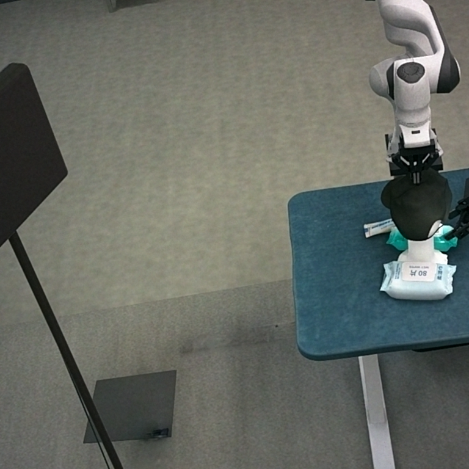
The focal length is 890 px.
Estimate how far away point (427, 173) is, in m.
2.427
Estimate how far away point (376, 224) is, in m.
2.753
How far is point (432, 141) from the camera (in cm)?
224.2
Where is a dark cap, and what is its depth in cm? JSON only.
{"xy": [413, 214], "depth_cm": 241.2}
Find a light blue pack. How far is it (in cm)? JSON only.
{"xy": [418, 275], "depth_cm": 250.7}
